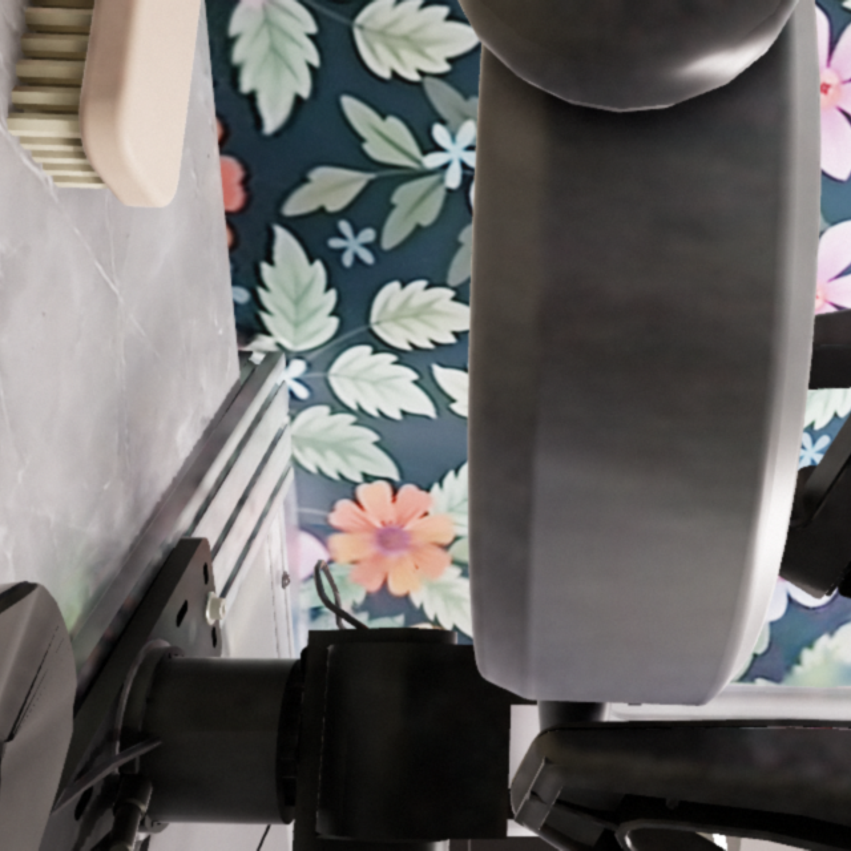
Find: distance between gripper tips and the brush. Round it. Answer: Around 33 centimeters.
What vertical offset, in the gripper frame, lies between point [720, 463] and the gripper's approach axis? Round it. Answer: Up: 1 centimeter.
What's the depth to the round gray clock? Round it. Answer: Around 10 centimeters.
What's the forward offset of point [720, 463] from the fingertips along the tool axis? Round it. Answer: Around 1 centimeter.
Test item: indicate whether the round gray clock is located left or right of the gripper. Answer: Right.
